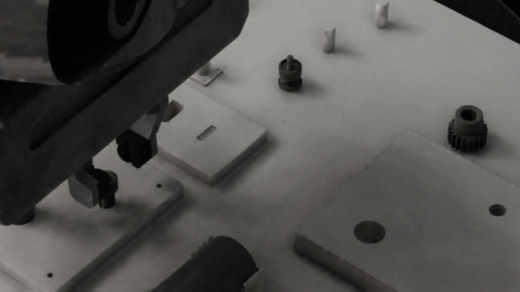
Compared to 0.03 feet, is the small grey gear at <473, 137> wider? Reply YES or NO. YES
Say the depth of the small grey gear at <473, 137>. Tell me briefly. Roughly 4.7 feet from the viewpoint.
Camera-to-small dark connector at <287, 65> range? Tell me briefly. 4.9 feet or so.
